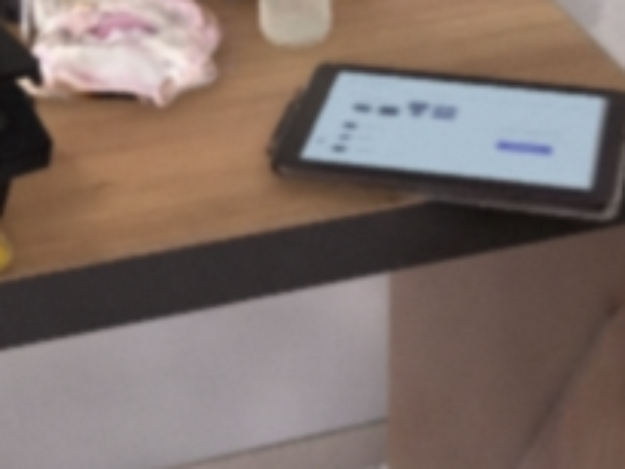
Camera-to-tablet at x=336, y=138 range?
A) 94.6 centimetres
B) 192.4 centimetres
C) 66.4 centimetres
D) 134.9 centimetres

A

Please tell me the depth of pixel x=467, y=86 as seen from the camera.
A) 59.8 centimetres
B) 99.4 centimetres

B

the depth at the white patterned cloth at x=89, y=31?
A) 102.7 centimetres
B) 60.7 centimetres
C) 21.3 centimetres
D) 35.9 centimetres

A

